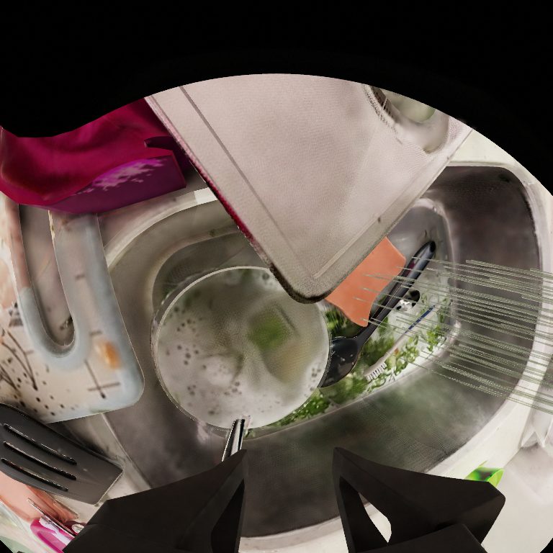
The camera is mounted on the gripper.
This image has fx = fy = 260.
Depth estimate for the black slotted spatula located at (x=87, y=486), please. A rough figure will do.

10 cm

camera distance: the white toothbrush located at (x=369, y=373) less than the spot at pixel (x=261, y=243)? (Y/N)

N

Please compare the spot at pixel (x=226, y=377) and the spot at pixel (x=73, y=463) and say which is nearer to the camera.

The spot at pixel (x=73, y=463)

